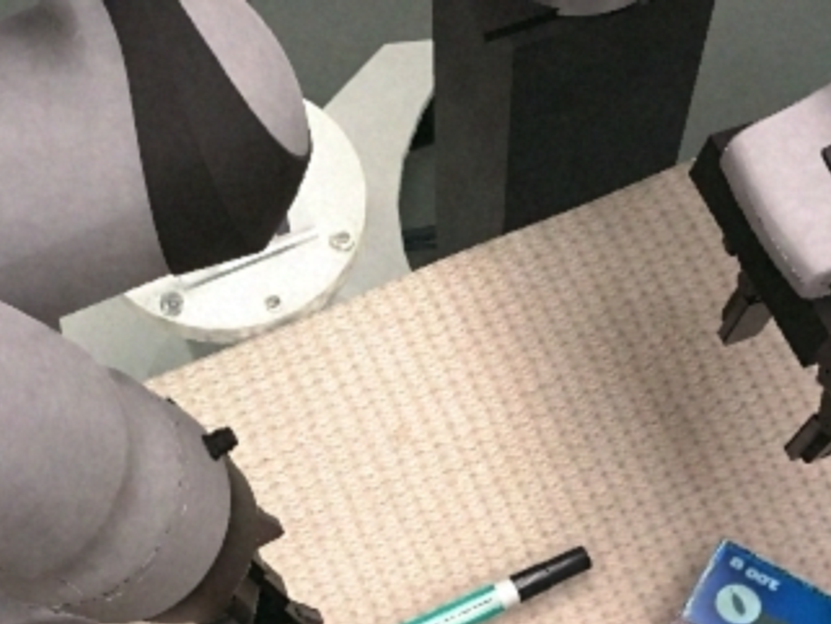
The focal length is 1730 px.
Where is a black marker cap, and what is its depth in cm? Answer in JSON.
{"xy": [573, 563], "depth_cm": 93.6}
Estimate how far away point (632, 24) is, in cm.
109.0
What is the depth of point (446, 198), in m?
1.45
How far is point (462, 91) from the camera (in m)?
1.24
